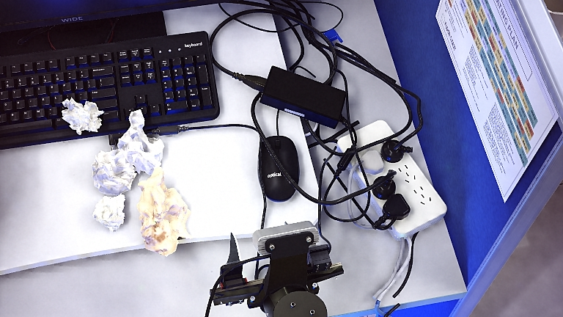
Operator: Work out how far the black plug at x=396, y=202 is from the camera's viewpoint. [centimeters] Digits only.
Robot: 120
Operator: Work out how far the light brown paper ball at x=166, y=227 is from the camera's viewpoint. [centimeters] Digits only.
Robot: 114
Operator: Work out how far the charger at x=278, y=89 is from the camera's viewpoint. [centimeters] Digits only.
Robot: 126
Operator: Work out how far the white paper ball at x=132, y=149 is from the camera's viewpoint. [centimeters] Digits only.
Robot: 117
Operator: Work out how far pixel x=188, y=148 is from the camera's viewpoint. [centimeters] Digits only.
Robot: 124
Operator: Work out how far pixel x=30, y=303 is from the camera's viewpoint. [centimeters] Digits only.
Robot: 117
